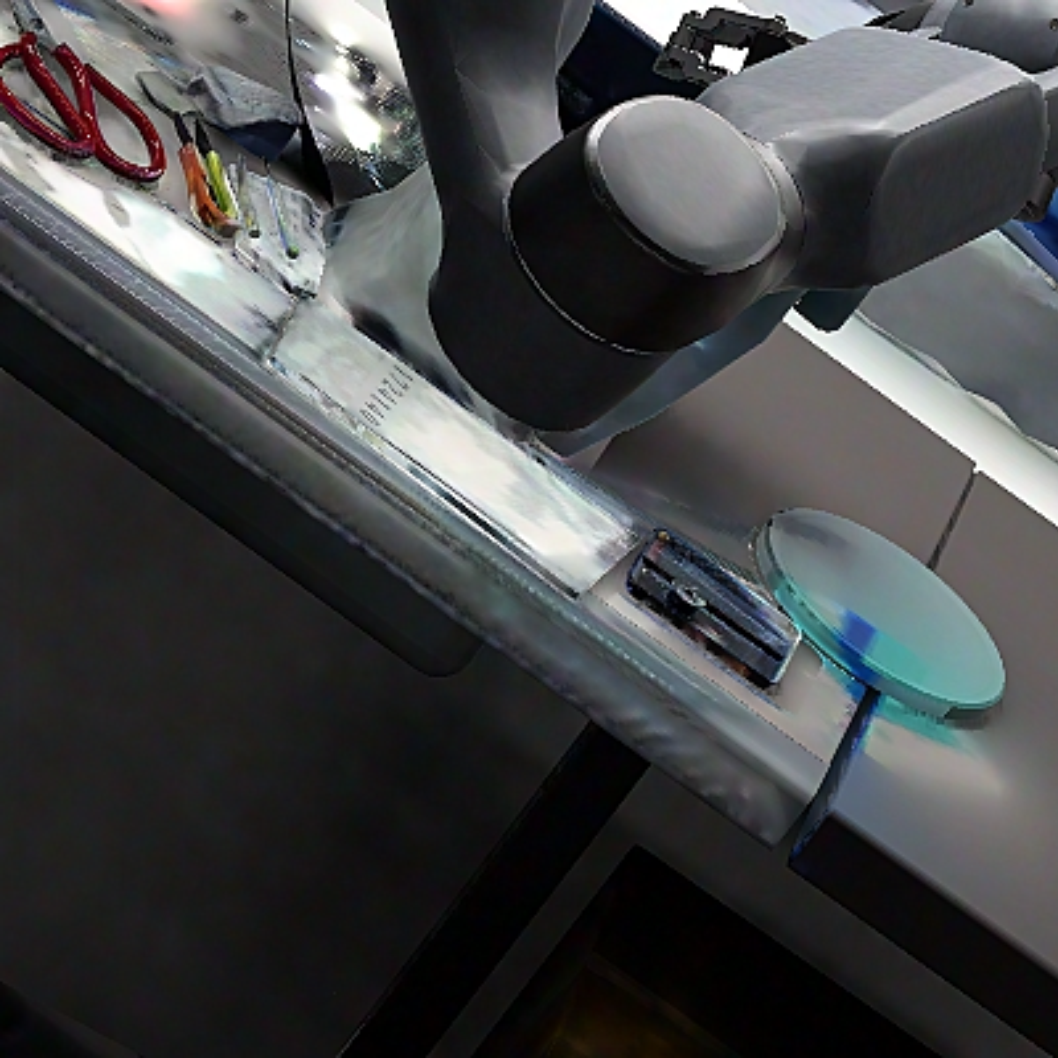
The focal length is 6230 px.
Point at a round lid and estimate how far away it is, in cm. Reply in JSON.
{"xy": [903, 601], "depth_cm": 325.6}
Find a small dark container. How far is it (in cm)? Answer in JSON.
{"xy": [728, 617], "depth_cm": 312.2}
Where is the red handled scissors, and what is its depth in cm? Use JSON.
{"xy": [30, 25], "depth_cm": 317.4}
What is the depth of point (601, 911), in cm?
327.1
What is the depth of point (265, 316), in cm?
308.6
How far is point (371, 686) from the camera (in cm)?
361.4
